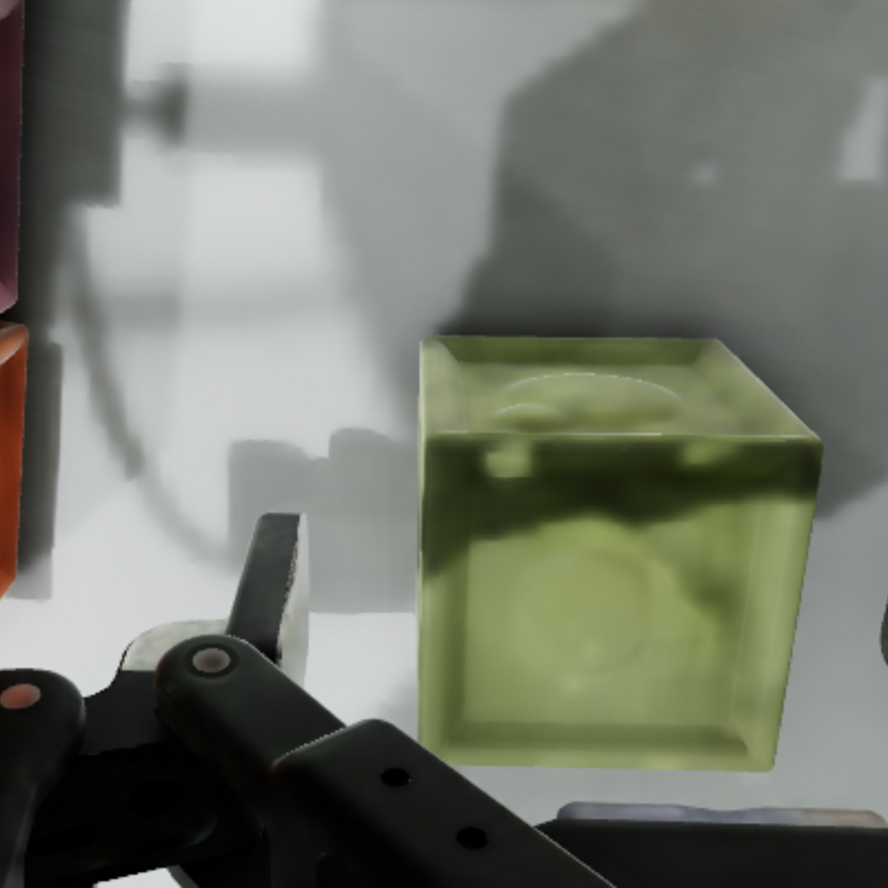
fingertips to the surface at 802,9 along approach axis:
3.6 centimeters
left or right from the jaws to the surface at 256,145:
left
the surface at 802,9 side relative to gripper (left/right):
right
the surface at 256,145 forward distance from tips along the gripper's pointing direction:
3.7 centimeters
required vertical TCP shift to the surface at 256,145, wrist frame:
up 5.6 centimeters
